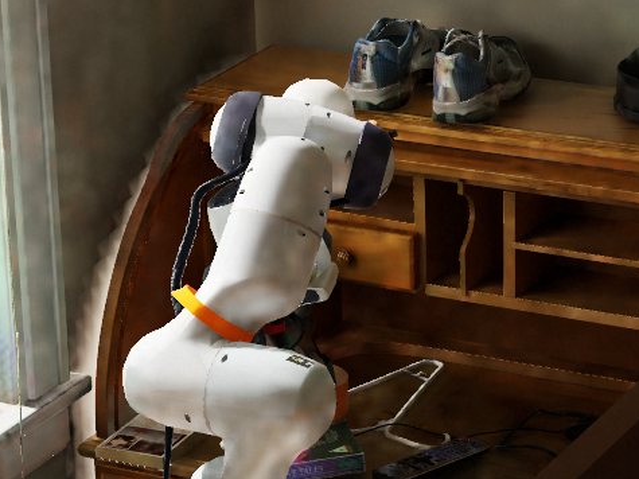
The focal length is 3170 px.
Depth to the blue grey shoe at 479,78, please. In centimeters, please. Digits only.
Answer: 431
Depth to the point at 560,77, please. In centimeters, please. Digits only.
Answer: 454
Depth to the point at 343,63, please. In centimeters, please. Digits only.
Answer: 461
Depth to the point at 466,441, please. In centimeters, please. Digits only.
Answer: 433
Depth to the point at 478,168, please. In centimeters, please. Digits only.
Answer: 431
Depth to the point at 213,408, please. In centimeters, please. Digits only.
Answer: 353
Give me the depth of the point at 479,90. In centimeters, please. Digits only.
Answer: 431
